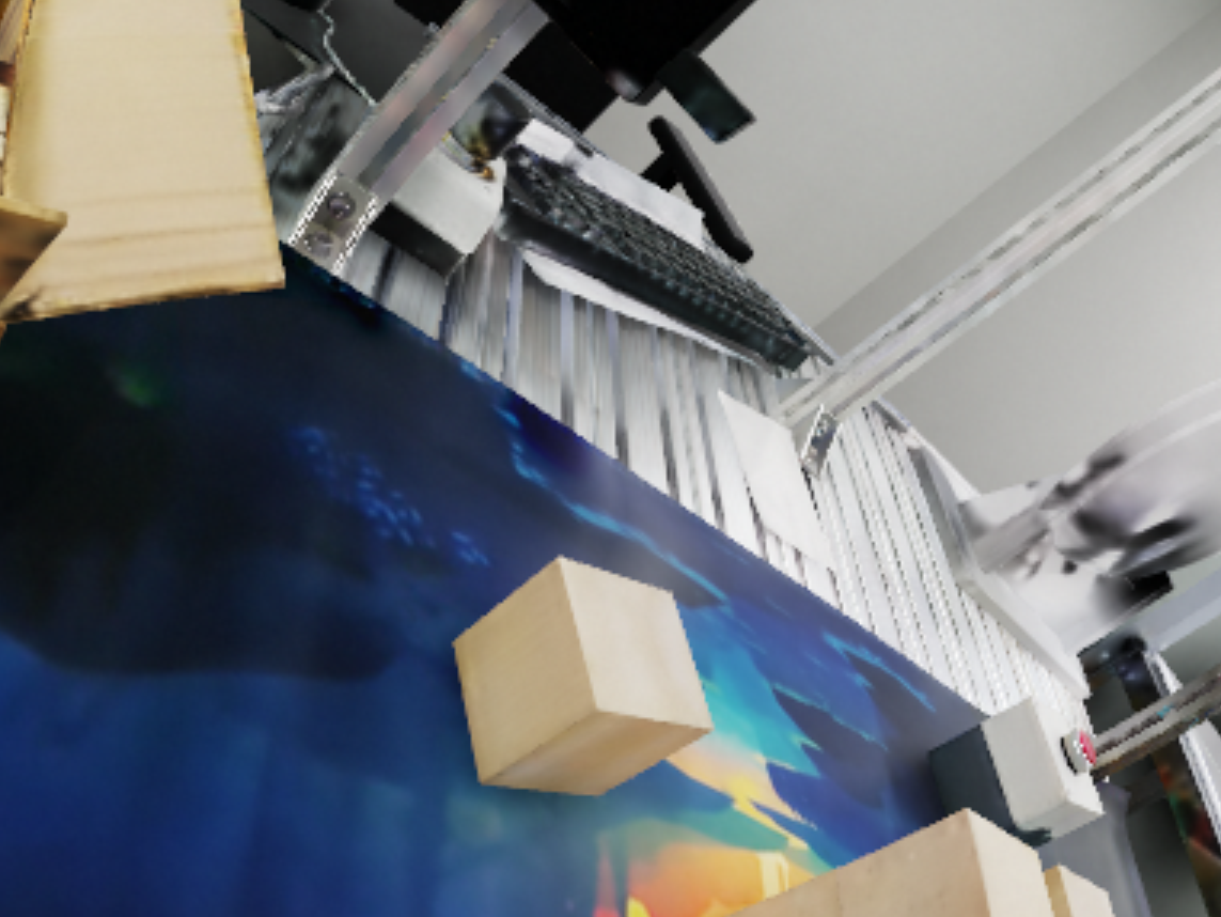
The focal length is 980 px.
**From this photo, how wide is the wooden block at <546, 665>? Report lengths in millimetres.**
83 millimetres

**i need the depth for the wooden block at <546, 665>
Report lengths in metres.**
0.317 metres

